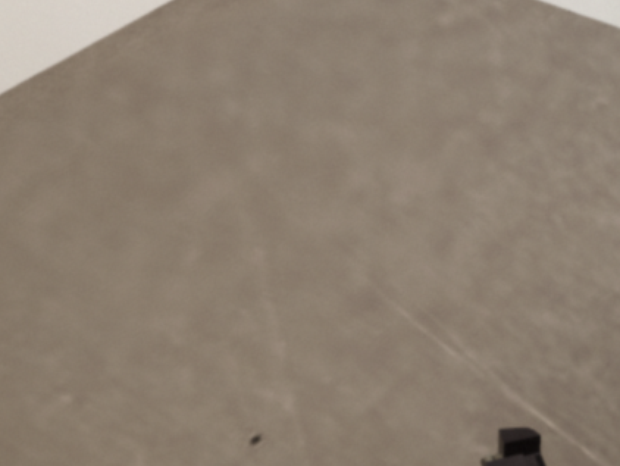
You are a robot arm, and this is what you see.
**How do the spot at pixel (365, 344) and the spot at pixel (522, 97) compare, which is closer to the camera?
(1) the spot at pixel (365, 344)
(2) the spot at pixel (522, 97)**
1

**Find the depth of the spot at pixel (0, 81).
(1) 122.0 centimeters
(2) 67.7 centimeters**
2

**Estimate the distance from the camera to the spot at pixel (453, 125).
(1) 30.4 centimeters
(2) 62.4 centimeters
(3) 43.5 centimeters
(4) 89.4 centimeters**
2

**How far is the spot at pixel (365, 344) from the spot at pixel (38, 124)?
(1) 11.6 centimeters
(2) 24.6 centimeters**
2

**How much distance separates the camera from the spot at pixel (38, 124)?
(1) 136.1 centimeters
(2) 31.0 centimeters
(3) 285.1 centimeters
(4) 64.9 centimeters**
4

**Looking at this photo, would you say the spot at pixel (340, 262) is nearer to the camera than the spot at pixel (100, 140)?
(1) Yes
(2) No**
1

**What's the spatial distance between the spot at pixel (100, 140) and the spot at pixel (453, 125)?
(1) 28.5 centimeters
(2) 18.5 centimeters**
2

